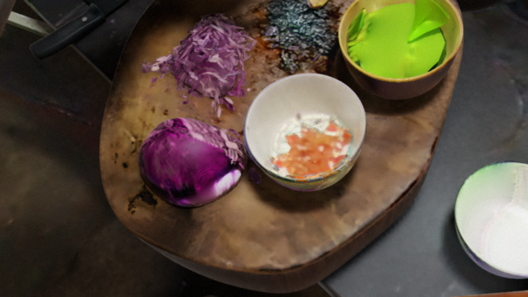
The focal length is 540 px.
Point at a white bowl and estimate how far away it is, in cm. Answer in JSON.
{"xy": [292, 104], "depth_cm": 53.0}
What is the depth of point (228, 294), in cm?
131.0
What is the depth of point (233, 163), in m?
0.508
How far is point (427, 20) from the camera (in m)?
0.517
